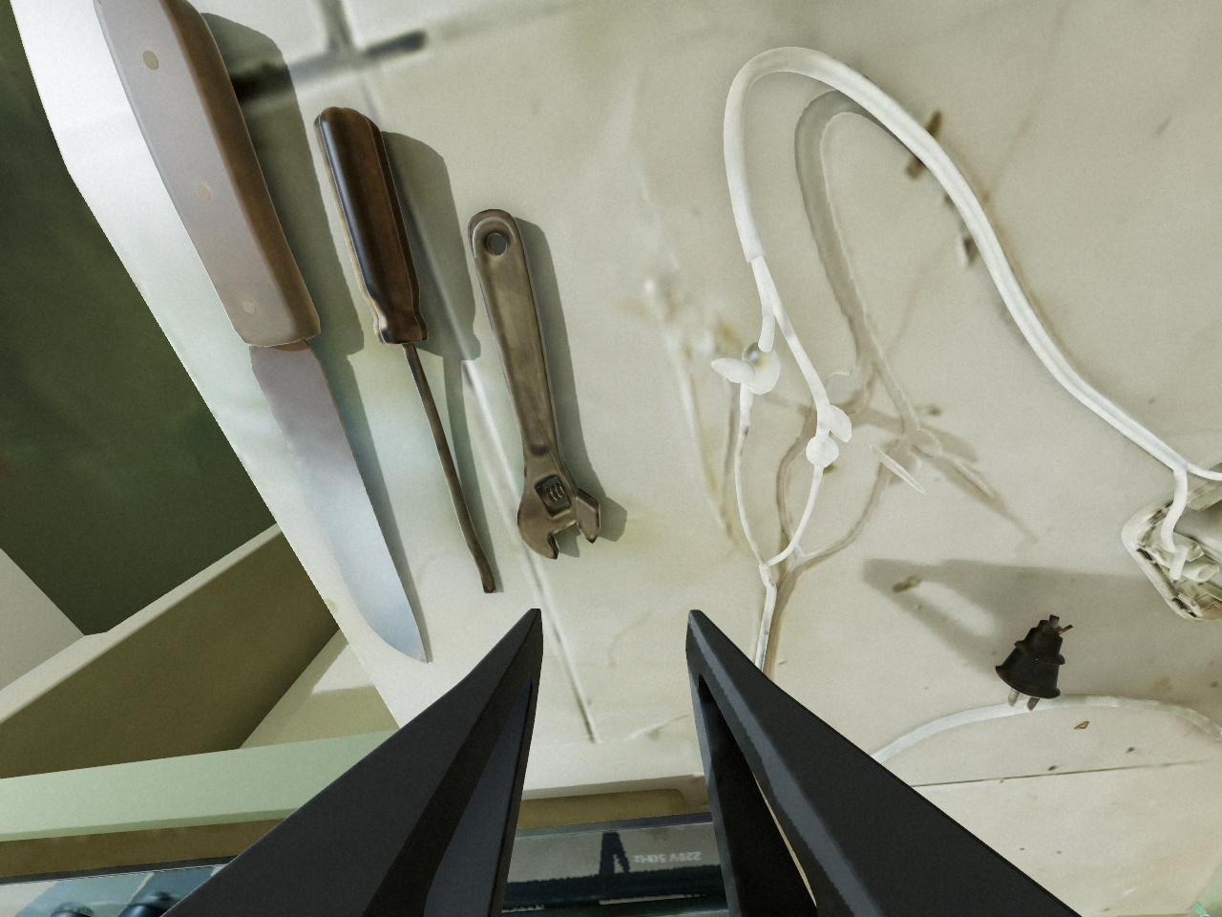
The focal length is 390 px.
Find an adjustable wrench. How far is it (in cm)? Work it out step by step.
Pixel: (496, 271)
Endpoints: (506, 212), (560, 529)
Size in pixels = √((560 - 506)² + (529 - 212)²) = 322 px
True size ≈ 14.8 cm
Depth = focal length · true size / size in pixels = 390 · 14.8 / 322 = 17.9 cm
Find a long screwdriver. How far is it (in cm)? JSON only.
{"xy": [348, 163], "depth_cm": 14.2}
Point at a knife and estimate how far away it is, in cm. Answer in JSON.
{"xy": [219, 213], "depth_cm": 15.3}
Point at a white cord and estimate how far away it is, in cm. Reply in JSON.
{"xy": [812, 62], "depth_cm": 13.2}
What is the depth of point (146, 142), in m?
0.144
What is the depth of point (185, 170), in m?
0.147
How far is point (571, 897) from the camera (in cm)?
27.8
